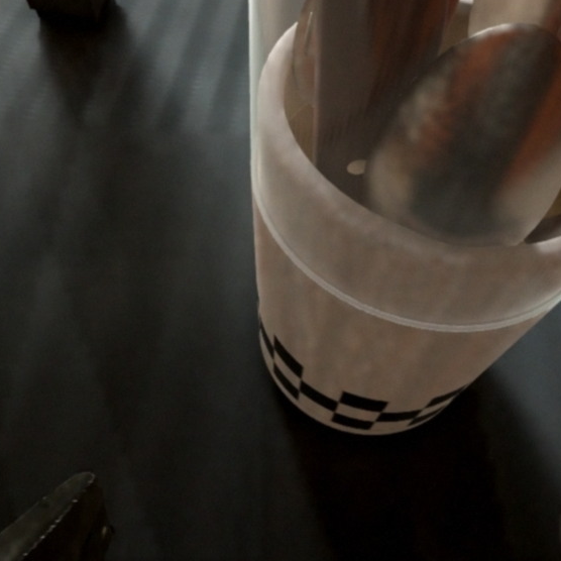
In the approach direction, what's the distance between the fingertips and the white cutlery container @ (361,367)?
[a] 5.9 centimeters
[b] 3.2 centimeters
a

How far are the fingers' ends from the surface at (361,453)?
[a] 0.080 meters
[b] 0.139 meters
b

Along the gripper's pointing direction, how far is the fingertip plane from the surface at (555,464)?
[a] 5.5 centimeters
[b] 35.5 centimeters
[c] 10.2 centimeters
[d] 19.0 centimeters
c

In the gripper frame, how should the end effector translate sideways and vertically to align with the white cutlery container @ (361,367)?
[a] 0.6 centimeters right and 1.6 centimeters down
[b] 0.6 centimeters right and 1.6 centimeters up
a

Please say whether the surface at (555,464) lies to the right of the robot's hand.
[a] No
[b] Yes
b

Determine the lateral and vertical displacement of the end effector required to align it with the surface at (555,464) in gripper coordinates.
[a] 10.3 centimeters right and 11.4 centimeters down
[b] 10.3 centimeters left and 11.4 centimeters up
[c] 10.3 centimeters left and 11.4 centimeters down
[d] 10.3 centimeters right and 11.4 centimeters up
a

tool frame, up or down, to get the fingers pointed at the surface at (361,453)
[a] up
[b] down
b

